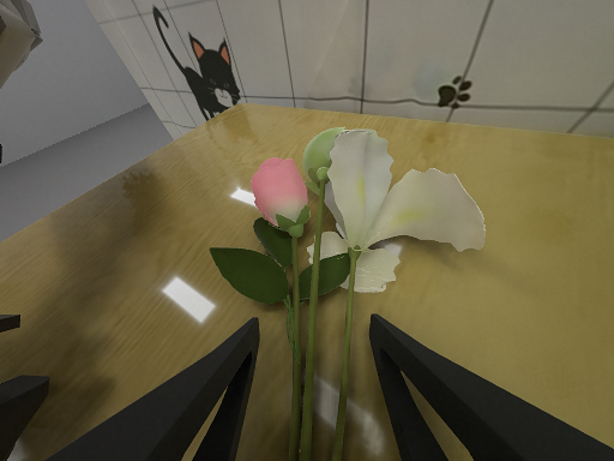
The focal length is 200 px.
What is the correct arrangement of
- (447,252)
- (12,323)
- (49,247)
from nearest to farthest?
(12,323), (447,252), (49,247)

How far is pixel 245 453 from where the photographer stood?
3.75 inches

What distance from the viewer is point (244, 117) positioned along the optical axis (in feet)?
1.186

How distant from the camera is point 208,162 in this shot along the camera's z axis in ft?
0.898

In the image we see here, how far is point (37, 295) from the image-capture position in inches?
6.61

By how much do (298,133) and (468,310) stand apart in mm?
280

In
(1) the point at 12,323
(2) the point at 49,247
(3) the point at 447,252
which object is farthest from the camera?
(2) the point at 49,247

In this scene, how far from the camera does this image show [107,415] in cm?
11.1

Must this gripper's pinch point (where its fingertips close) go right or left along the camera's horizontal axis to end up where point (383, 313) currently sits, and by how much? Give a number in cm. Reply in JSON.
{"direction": "right", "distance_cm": 4.4}

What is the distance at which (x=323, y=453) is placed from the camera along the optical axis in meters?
0.092

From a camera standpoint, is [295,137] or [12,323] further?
[295,137]

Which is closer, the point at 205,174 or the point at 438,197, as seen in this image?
the point at 438,197

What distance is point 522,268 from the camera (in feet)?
0.438

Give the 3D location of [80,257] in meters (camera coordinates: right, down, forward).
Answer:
(-0.214, 0.026, 0.190)

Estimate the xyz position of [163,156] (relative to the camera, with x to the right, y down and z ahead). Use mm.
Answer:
(-215, -111, 301)

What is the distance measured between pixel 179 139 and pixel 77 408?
0.343m

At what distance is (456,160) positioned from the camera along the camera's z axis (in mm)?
212

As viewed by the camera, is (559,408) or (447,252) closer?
(559,408)

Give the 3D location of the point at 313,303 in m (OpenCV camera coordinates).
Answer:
(0.004, 0.039, 0.108)

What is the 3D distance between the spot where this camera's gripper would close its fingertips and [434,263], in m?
0.100

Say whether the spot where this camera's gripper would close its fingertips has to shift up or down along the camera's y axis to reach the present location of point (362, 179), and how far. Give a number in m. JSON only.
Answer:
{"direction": "up", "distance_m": 0.083}

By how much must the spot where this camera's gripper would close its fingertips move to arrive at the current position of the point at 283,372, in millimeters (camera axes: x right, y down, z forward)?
(-17, 32, 12)

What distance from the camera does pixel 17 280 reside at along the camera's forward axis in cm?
18.2

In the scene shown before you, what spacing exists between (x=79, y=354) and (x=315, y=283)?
16.6 centimetres

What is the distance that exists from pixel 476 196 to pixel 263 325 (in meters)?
0.207

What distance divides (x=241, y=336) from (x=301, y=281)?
6.9 cm

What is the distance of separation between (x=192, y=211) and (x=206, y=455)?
195 millimetres
